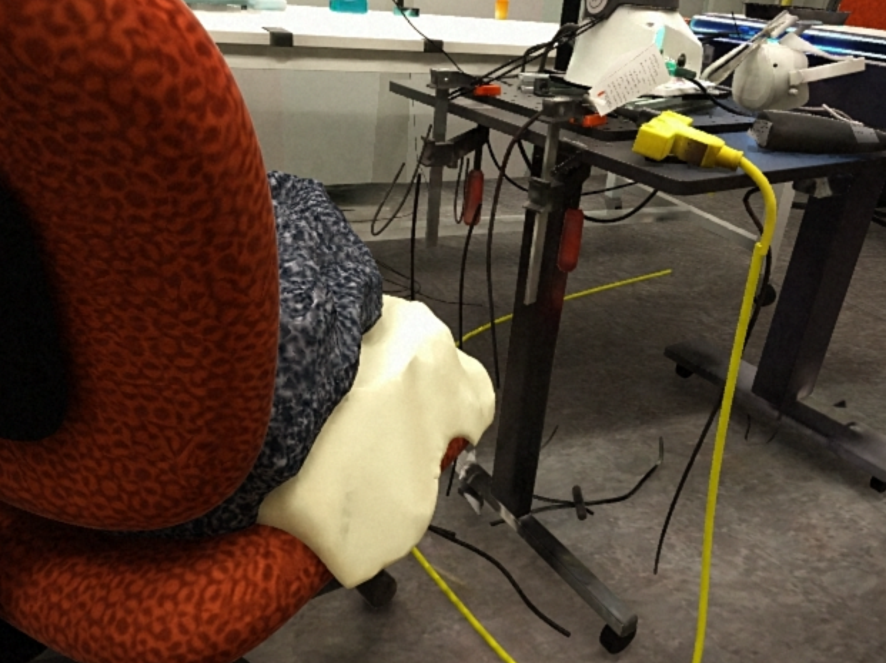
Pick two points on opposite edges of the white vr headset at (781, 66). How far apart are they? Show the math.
Real span: about 12.5 cm
Edge pixels: (757, 34), (807, 101)
Apparent span = sqrt((807 - 757)^2 + (101 - 34)^2) = 84 px
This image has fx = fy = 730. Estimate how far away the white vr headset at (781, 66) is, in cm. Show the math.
Distance = focal length * real span / apparent span = 730 * 12.5 / 84 = 108.6 cm
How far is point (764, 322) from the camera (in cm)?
231.3
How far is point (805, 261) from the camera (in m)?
1.535
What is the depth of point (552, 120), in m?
0.817
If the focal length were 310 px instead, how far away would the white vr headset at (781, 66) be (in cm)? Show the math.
Distance = focal length * real span / apparent span = 310 * 12.5 / 84 = 46.1 cm
